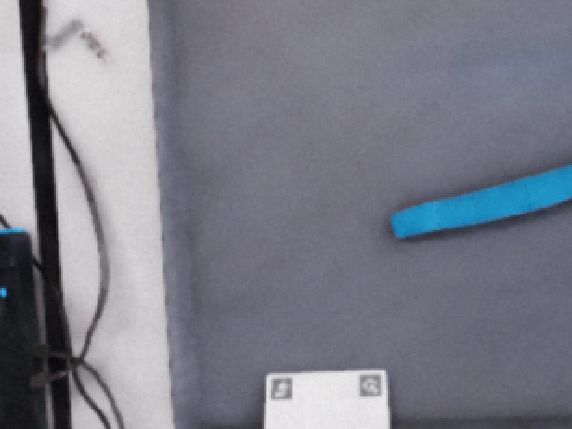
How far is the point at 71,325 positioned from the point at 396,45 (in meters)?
0.439

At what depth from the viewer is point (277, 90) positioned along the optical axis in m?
0.498

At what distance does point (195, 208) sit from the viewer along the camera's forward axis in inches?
20.07

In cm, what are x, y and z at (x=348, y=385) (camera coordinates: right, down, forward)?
(6.3, 16.7, 45.4)

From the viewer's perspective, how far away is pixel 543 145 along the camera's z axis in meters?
0.432

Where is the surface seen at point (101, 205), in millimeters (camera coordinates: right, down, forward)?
(-186, -6, 538)

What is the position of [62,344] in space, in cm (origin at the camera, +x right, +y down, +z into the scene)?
(-23.0, 14.0, 53.9)

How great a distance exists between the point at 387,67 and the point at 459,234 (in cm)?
17.7

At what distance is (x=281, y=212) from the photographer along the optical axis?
1.602 feet

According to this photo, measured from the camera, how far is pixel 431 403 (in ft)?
1.439

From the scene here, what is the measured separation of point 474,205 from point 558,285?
0.365 ft

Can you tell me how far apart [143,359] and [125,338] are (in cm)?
2.9

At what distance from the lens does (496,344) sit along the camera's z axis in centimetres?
42.8

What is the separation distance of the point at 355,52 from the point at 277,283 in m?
0.239

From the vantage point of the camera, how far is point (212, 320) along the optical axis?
497 millimetres

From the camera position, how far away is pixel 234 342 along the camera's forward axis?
0.490 m

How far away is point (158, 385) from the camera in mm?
509
